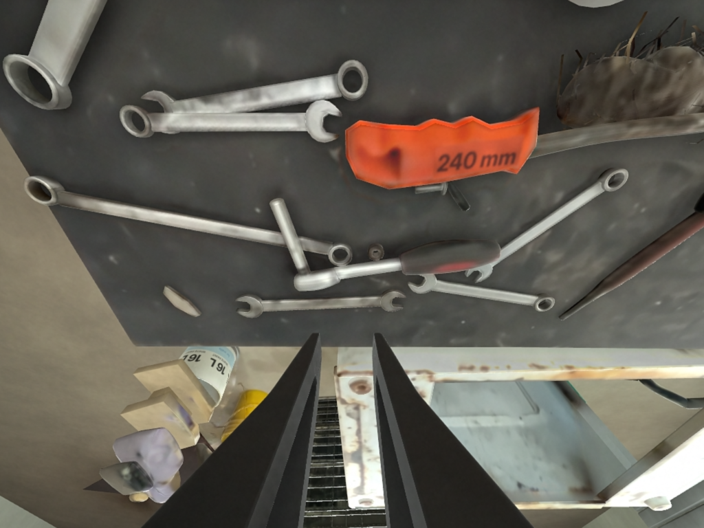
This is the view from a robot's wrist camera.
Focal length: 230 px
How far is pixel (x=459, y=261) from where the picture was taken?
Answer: About 0.149 m.
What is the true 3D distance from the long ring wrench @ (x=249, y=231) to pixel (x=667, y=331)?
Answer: About 0.369 m.
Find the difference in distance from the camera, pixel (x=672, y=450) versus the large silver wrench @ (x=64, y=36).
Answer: About 0.217 m.
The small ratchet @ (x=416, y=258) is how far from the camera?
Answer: About 0.153 m.
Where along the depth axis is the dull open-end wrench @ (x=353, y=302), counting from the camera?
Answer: About 0.188 m.
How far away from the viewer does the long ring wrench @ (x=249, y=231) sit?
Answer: About 0.156 m.
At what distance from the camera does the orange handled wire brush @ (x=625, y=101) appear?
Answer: About 0.113 m.
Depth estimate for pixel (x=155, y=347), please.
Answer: About 1.339 m.
